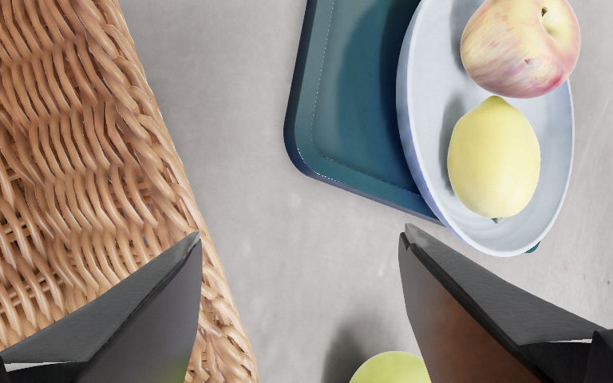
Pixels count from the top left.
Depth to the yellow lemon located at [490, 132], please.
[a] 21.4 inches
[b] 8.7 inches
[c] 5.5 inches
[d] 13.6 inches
[d] 13.6 inches
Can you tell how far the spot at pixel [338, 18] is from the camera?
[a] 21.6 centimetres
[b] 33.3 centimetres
[b] 33.3 centimetres
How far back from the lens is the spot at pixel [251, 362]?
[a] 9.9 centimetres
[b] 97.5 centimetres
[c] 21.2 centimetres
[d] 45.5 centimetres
[c] 21.2 centimetres
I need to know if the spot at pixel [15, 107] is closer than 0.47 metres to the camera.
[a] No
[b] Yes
[b] Yes
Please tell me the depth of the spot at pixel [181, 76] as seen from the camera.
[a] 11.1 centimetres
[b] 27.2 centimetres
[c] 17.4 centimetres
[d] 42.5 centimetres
[b] 27.2 centimetres
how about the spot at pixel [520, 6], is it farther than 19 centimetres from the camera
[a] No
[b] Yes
[b] Yes
